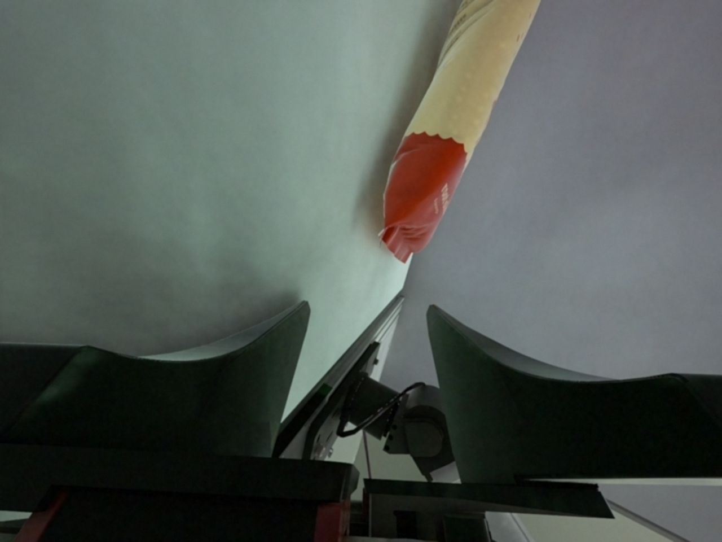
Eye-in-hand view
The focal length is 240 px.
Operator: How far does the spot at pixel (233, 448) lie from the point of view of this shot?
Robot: Around 7.6 centimeters
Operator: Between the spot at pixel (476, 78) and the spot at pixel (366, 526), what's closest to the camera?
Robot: The spot at pixel (366, 526)
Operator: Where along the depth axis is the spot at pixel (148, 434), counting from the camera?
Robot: Around 4.6 centimeters
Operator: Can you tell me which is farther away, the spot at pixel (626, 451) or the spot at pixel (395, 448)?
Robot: The spot at pixel (395, 448)
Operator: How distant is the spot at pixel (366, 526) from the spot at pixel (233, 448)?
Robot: Around 5.1 centimeters
